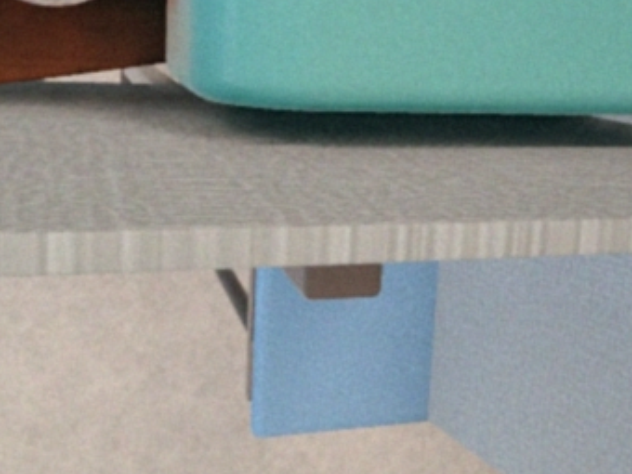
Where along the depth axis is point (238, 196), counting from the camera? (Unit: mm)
194
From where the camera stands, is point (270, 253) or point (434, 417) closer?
point (270, 253)
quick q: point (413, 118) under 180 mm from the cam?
No
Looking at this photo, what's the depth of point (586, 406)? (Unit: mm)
562
